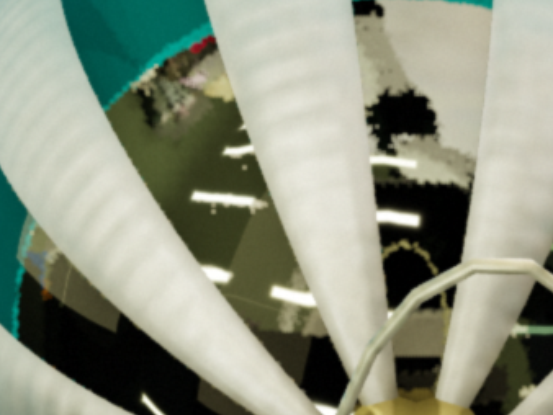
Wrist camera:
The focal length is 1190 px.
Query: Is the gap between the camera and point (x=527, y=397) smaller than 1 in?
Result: No
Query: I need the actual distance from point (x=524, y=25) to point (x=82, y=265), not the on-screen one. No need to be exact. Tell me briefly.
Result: Straight-line distance, point (x=524, y=25) to point (x=82, y=265): 1 in.
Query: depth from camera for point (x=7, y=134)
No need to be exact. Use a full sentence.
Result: Point (x=7, y=134) sits 3 in from the camera.
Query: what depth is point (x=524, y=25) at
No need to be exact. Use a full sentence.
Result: Point (x=524, y=25) is at a depth of 3 in.
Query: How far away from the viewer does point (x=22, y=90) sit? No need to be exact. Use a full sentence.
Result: Looking through the camera, point (x=22, y=90) is about 3 in away.
